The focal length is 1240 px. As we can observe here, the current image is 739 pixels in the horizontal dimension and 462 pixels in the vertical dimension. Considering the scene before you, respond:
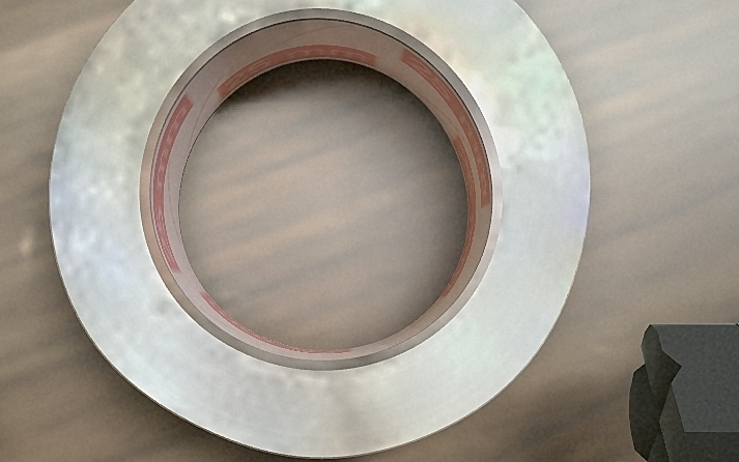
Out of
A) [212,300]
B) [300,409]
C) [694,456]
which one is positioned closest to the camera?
[694,456]

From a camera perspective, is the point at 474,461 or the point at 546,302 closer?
the point at 546,302

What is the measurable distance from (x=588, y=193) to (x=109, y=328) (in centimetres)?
6.1

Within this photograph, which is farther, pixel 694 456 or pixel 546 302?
pixel 546 302

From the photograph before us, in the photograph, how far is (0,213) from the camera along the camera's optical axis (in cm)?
17.9

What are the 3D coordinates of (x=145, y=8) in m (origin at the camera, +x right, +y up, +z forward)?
(-0.028, 0.027, 0.153)

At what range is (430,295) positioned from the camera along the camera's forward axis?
18.1 cm

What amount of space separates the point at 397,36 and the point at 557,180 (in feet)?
0.087

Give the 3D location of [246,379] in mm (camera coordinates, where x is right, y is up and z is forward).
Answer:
(-15, -18, 151)

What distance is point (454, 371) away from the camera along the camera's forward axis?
151 millimetres

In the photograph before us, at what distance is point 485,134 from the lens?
15.4 centimetres

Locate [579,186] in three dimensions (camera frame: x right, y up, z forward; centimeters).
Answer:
(2.6, 0.5, 15.3)

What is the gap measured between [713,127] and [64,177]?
0.094m

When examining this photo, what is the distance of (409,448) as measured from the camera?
17.9cm

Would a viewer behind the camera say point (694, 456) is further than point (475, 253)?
No

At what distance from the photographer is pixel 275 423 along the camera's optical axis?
15.1cm

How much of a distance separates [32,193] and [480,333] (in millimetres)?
71

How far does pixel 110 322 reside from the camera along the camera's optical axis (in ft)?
0.494

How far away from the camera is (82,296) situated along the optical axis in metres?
0.151

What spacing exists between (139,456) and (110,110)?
5.4 centimetres

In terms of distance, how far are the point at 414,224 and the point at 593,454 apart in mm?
42

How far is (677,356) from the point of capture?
13.5 centimetres

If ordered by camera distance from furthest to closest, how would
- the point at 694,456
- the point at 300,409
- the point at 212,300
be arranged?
the point at 212,300
the point at 300,409
the point at 694,456
